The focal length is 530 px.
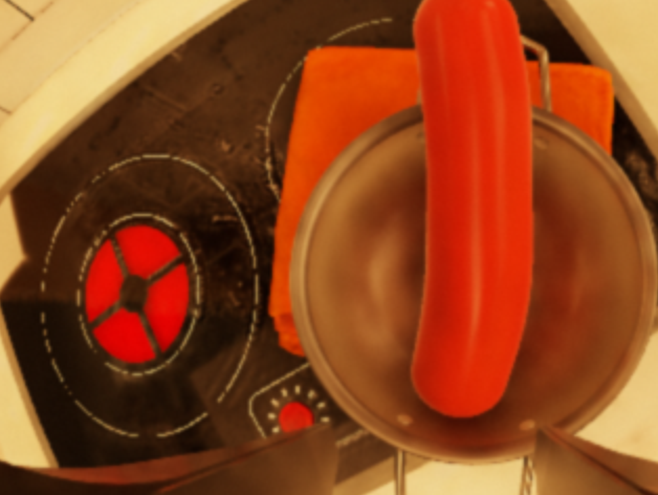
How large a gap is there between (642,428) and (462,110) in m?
0.120

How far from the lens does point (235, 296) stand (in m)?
0.185

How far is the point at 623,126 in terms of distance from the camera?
0.157m

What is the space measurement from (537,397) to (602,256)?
45 mm

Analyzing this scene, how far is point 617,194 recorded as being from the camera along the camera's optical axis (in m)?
0.125

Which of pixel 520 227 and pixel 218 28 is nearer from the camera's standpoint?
pixel 520 227

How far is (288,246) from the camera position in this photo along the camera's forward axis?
177 mm

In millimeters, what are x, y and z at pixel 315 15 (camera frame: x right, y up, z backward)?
(-9, 90, -195)

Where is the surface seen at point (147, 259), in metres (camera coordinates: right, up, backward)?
(-0.070, -0.003, -0.198)

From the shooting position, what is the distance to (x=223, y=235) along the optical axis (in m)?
0.190

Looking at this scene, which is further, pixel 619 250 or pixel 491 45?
pixel 619 250

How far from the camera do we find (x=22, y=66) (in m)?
0.221

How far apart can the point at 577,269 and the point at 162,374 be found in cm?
15.0

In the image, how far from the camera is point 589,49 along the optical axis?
164mm

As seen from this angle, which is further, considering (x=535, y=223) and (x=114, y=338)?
(x=114, y=338)

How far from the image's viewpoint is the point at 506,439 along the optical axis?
0.126 metres

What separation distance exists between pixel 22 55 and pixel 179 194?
117 millimetres
